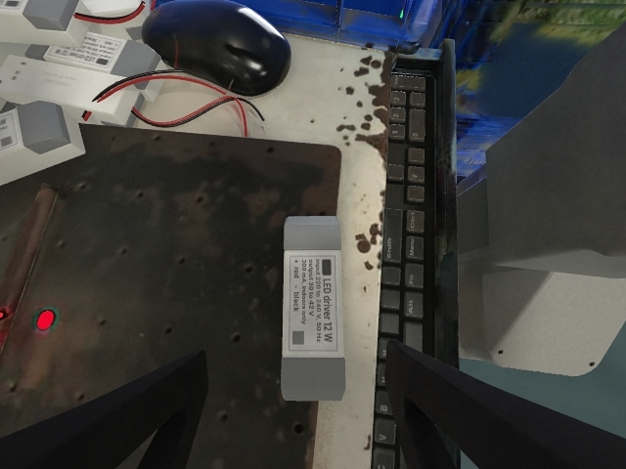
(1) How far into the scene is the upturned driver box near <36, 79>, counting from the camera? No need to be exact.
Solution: 17 centimeters.
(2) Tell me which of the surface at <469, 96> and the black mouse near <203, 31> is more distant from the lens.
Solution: The surface at <469, 96>.
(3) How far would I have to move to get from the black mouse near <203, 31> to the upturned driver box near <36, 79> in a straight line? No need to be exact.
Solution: 12 centimeters.
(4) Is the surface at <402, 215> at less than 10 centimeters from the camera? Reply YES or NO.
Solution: NO.
